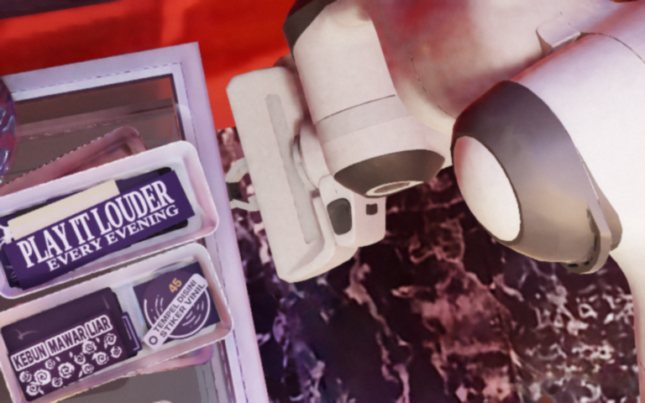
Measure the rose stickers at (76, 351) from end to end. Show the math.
Actual size ≈ 9.3 cm
Edges: (16, 378), (118, 333)
Size in the image = sqrt((118 - 16)^2 + (378 - 333)^2) = 111 px
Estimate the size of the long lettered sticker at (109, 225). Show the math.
Actual size ≈ 16.1 cm
Edges: (12, 269), (184, 192)
Size in the image = sqrt((184 - 12)^2 + (269 - 192)^2) = 188 px
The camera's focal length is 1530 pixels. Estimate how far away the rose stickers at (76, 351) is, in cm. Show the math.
Depth = focal length * actual size / size in the image = 1530 * 9.3 / 111 = 128.2 cm
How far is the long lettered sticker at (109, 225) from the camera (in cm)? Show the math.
Depth = focal length * actual size / size in the image = 1530 * 16.1 / 188 = 131.0 cm
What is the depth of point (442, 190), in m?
2.401
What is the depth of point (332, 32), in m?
1.237
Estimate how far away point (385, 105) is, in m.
1.237
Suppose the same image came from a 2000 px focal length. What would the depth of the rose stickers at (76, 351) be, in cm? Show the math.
Depth = focal length * actual size / size in the image = 2000 * 9.3 / 111 = 167.6 cm
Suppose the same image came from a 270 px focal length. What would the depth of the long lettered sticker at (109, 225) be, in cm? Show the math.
Depth = focal length * actual size / size in the image = 270 * 16.1 / 188 = 23.1 cm
